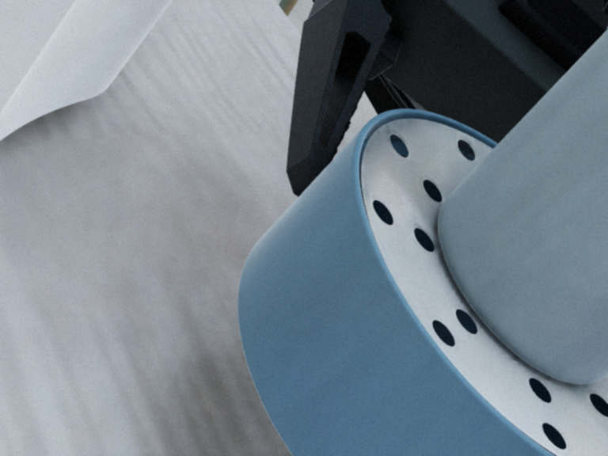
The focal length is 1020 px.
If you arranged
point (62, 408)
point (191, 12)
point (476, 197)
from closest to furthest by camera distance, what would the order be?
point (476, 197), point (62, 408), point (191, 12)

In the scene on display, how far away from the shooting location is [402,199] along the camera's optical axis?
25.0 centimetres

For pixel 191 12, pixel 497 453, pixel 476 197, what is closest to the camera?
pixel 497 453

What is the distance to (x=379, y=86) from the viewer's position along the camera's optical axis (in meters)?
0.80

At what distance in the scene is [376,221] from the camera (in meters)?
0.23

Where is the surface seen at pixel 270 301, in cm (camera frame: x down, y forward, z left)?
(1.8, 24.7, 0.8)

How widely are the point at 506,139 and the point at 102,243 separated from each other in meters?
0.14

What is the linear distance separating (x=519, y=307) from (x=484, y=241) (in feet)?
0.06

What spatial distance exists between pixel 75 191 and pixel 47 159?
15 millimetres

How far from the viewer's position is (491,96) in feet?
1.12

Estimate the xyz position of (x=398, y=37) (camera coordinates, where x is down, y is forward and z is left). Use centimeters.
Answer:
(-6.2, 33.2, -3.1)

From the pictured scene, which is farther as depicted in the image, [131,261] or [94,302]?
[131,261]

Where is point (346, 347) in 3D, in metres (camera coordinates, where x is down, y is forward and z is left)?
(0.026, 0.225, -0.009)

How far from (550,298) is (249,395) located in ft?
0.43

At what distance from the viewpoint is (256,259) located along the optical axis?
0.26 meters

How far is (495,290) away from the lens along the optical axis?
232 mm

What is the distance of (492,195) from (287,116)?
233 millimetres

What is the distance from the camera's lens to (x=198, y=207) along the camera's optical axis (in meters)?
0.37

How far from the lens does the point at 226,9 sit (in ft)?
1.60

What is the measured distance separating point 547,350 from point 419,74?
0.452ft

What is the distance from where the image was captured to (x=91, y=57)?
12.33 inches

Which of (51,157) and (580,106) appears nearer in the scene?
(580,106)
